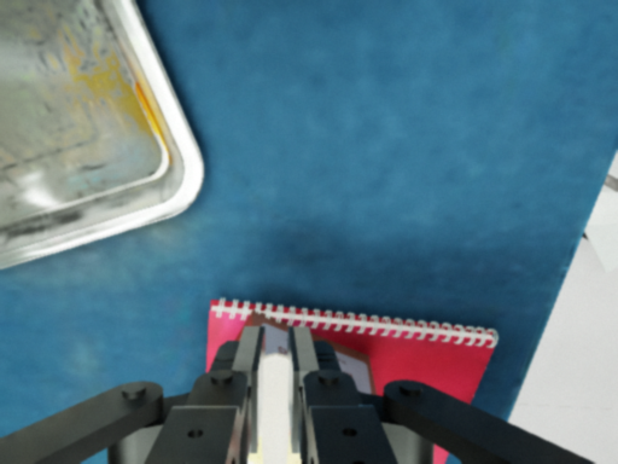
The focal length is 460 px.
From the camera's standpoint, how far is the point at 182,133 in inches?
9.94

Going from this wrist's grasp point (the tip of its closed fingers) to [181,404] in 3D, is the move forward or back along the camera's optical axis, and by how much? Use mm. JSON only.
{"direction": "back", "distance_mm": 40}

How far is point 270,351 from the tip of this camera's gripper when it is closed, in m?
0.148

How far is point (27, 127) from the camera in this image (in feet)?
0.857

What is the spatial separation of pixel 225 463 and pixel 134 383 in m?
0.041

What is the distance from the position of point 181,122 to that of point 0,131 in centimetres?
10.7

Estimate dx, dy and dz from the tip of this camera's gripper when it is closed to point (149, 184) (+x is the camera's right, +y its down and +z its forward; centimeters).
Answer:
(-8.7, -7.1, 13.4)

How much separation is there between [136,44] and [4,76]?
0.081m

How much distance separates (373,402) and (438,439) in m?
0.020

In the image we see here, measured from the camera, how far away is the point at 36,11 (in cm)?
23.5

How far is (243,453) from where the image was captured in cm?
10.5

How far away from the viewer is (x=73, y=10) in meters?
0.235

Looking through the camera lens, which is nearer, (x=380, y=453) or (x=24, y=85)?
(x=380, y=453)

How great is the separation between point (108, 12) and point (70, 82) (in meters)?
0.044

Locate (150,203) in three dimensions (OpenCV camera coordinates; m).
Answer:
(-0.094, -0.017, 0.272)

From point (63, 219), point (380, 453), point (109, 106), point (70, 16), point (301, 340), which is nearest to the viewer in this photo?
point (380, 453)

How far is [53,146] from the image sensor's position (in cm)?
26.7

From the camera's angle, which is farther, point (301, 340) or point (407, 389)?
point (301, 340)

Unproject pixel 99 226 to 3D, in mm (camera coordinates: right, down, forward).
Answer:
(-126, -3, 276)

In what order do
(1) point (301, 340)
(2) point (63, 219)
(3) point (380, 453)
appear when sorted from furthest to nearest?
(2) point (63, 219)
(1) point (301, 340)
(3) point (380, 453)

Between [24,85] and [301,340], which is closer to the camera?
[301,340]

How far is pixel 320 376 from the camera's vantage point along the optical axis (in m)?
0.106

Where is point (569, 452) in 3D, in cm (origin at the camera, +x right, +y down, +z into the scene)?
(4.6, 3.9, 8.1)

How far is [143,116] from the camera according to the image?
0.260 metres

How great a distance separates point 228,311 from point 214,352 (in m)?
0.036

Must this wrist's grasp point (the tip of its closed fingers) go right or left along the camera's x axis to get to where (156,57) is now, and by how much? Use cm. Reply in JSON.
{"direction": "left", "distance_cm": 6.8}

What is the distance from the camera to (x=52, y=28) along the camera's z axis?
239 mm
